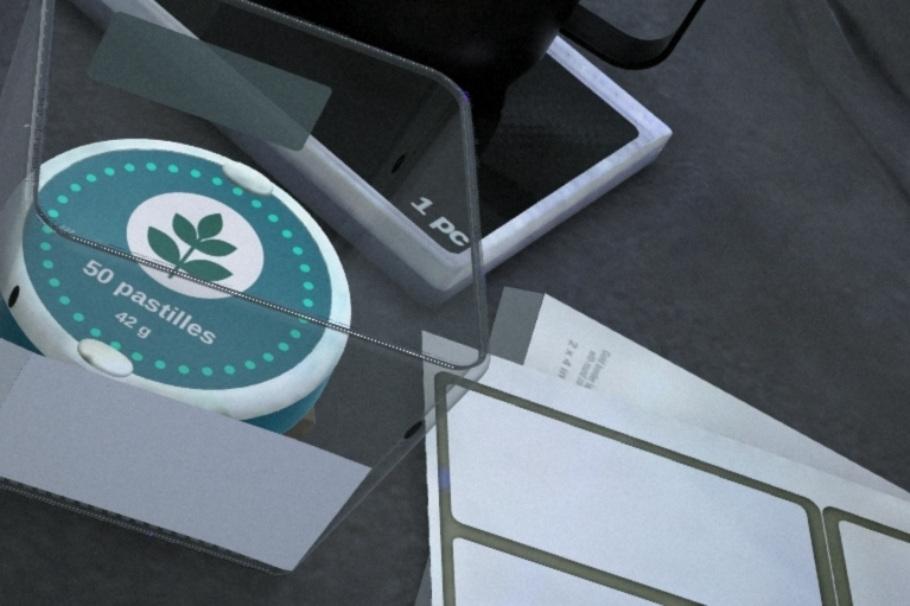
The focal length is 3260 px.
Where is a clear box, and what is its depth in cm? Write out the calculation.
Pixel: (118, 421)
Endpoints: (145, 535), (308, 21)
Span in pixels = sqrt((308 - 145)^2 + (535 - 21)^2) = 539 px
Real span: about 11.9 cm
Distance from the camera = focal length * real span / span in pixels = 3260 * 11.9 / 539 = 72.0 cm
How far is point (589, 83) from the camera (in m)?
0.867
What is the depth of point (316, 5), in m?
0.812
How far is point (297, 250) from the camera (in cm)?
69.6
